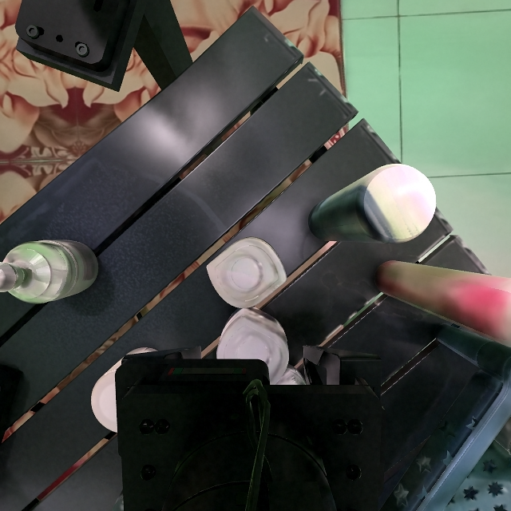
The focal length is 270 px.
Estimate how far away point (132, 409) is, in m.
0.10
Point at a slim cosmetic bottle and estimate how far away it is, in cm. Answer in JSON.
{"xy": [400, 282], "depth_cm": 18.7}
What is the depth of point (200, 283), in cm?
23.4
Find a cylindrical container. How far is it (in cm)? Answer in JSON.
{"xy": [398, 199], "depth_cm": 11.1}
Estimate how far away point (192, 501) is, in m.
0.07
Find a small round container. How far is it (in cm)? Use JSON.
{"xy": [74, 268], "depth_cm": 19.9}
